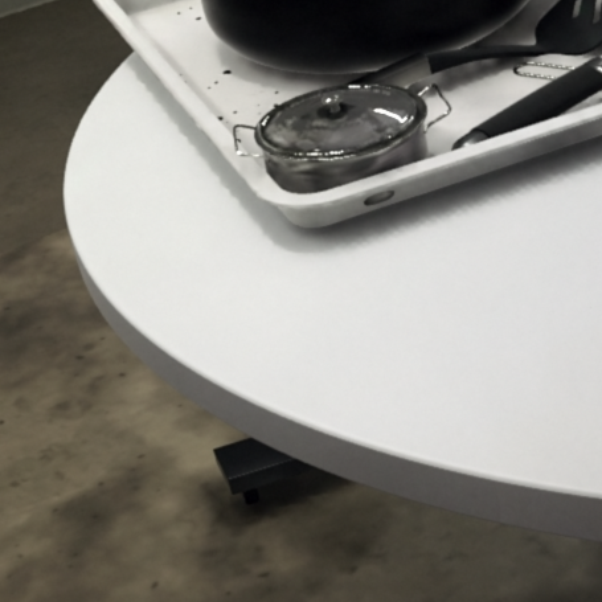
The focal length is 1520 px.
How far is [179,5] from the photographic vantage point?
1171mm

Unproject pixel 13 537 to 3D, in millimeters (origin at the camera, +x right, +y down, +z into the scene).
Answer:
(-336, 277, 1793)

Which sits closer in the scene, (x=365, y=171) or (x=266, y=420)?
(x=266, y=420)

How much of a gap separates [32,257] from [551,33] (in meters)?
1.51

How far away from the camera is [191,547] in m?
1.73

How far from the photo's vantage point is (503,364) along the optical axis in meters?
0.70

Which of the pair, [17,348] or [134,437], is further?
[17,348]

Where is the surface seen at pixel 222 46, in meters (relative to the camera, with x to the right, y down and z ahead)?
(-0.056, -0.181, 1.081)

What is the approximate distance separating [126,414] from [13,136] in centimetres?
99.2

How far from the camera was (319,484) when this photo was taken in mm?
1789

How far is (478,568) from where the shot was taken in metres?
1.63

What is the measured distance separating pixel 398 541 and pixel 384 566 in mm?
42

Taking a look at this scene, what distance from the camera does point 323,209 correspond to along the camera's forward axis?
82.1cm

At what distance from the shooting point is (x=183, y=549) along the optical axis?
5.669ft

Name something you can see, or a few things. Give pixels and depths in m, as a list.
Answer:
- black handled utensil (574, 87): 0.870 m
- black slotted utensil (569, 36): 0.980 m

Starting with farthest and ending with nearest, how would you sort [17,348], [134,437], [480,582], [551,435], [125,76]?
1. [17,348]
2. [134,437]
3. [480,582]
4. [125,76]
5. [551,435]

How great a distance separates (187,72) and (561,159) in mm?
308

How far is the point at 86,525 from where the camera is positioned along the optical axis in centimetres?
179.1
